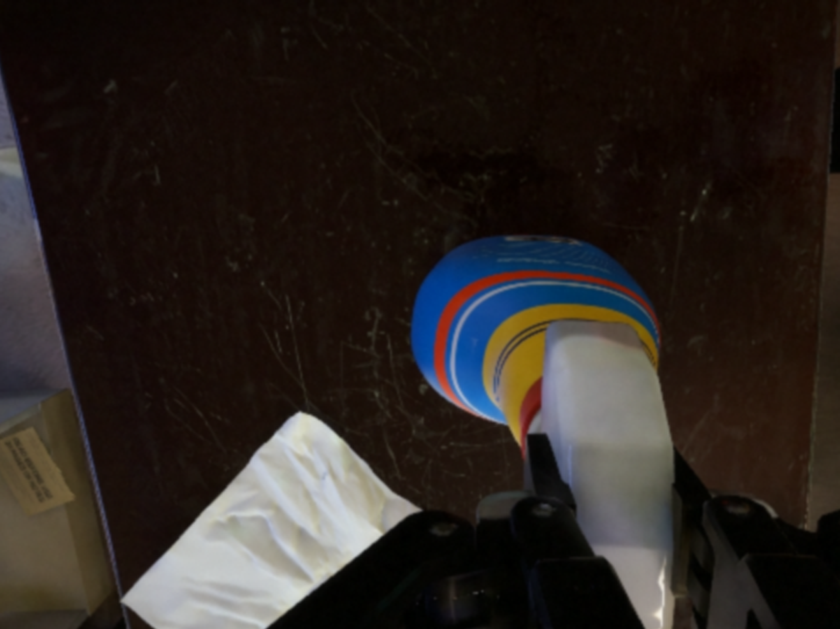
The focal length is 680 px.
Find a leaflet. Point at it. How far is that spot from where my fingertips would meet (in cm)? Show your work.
Where the fingertips would meet: pixel (592, 470), depth ≈ 17.0 cm
Leaflet: pixel (30, 484), depth ≈ 122.8 cm
Ahead = object depth − fingertip depth = 122.8 − 17.0 = 105.8 cm
Right of the fingertips ≈ -80.4 cm
Down from the fingertips ≈ 20.9 cm
Distance = √(ahead² + right² + down²) = √(105.8² + (-80.4)² + 20.9²) = 134.5 cm
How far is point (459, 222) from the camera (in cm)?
41.7
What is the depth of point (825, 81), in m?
0.396
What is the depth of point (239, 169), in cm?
41.0
